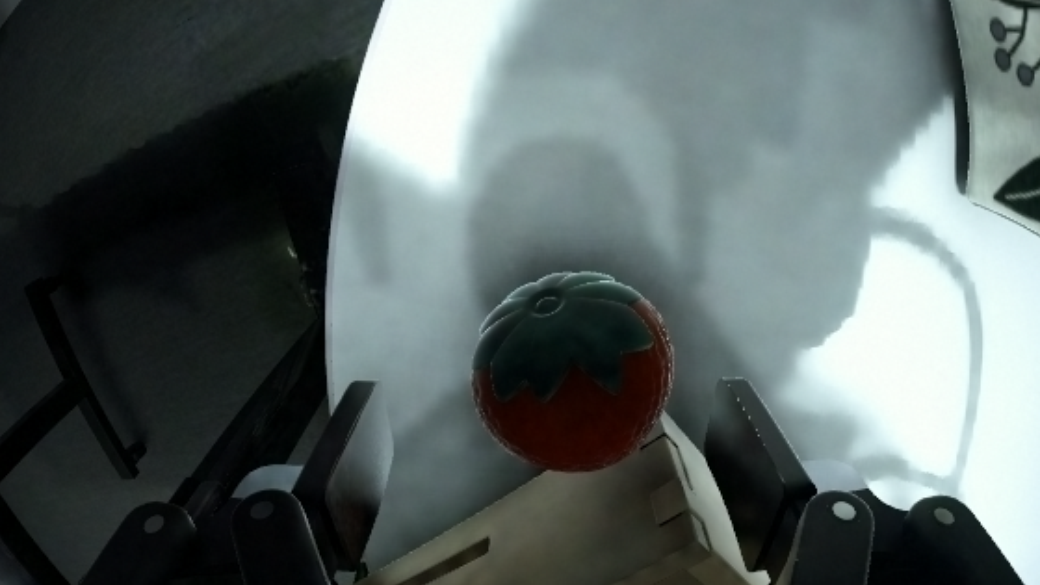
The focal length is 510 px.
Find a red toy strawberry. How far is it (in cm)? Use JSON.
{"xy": [532, 377], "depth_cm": 9.4}
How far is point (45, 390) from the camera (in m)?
1.05
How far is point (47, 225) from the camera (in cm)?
81.6
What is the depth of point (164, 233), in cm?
84.7
